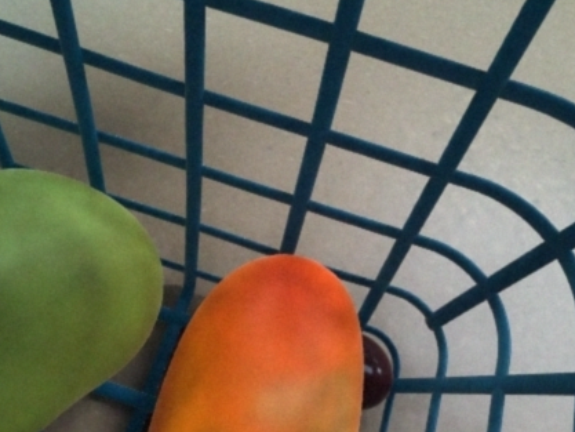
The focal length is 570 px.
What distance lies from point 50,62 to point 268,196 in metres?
0.14

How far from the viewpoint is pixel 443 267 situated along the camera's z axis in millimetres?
221

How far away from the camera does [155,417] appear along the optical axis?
164 millimetres

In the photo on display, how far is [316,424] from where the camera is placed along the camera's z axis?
14.2 cm

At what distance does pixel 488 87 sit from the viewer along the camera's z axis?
10.8cm

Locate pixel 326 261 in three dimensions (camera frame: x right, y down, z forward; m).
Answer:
(0.015, 0.018, 0.219)

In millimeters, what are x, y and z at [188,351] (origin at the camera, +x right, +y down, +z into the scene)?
(-28, 38, 162)

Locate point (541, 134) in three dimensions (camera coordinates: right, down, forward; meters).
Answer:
(0.112, -0.036, 0.246)

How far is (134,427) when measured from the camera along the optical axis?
19.0 centimetres

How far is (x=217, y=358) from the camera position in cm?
15.0

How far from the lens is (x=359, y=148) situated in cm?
13.2

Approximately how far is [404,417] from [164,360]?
87mm

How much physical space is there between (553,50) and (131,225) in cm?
21.5

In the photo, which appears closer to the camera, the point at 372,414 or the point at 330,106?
the point at 330,106

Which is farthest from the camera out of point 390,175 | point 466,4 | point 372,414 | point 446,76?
point 466,4

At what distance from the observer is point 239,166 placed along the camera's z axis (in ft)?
0.76

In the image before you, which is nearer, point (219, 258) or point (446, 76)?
point (446, 76)

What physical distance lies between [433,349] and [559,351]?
49 mm

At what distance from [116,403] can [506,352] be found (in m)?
0.13

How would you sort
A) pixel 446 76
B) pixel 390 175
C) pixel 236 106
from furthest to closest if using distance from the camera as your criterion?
pixel 390 175, pixel 236 106, pixel 446 76

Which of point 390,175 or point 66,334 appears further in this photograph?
point 390,175

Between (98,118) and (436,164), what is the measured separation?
0.516ft

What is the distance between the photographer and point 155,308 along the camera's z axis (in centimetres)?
16.8
